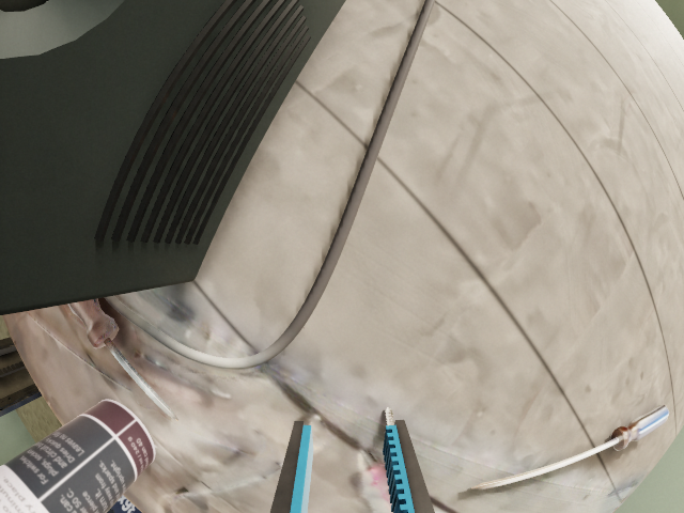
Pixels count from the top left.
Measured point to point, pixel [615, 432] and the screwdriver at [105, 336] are 363 millimeters apart.
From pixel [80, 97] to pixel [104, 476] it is 173 millimeters.
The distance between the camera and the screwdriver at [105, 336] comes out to 121 millimeters.
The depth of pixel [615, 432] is 133 millimeters.
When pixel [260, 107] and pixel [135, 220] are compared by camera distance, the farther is pixel [260, 107].
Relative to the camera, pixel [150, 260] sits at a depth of 86 millimeters.
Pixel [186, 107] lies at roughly 68 millimeters from the camera.
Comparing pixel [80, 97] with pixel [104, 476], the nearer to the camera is pixel [80, 97].
